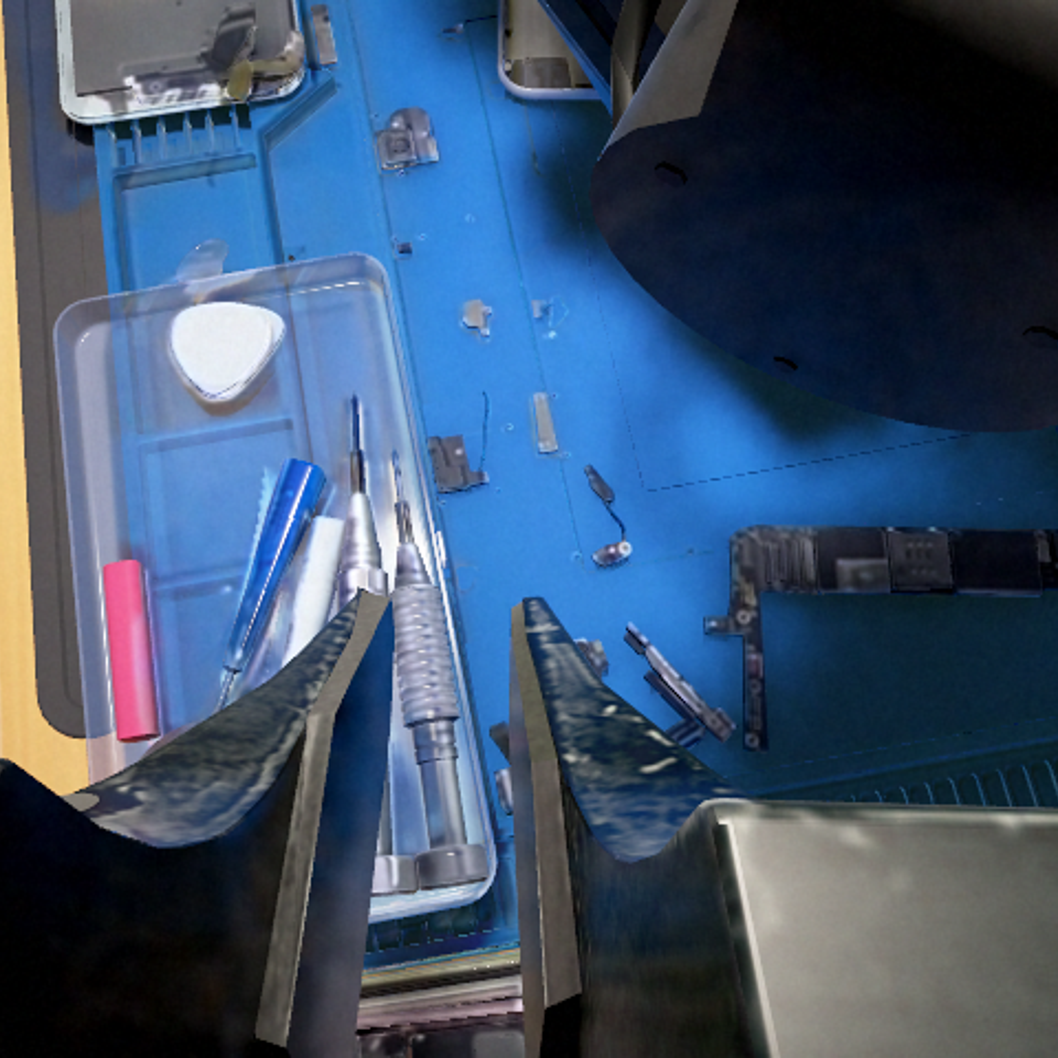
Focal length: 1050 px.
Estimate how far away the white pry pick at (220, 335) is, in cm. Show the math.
Real span ≈ 2.7 cm
Edge pixels: (184, 372), (250, 306)
Span in the image = √((250 - 184)² + (372 - 306)²) = 93 px
Depth = focal length × real span / span in the image = 1050 × 2.7 / 93 = 30.5 cm
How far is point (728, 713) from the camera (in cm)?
27.6
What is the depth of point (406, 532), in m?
0.273
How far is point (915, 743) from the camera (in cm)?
27.0
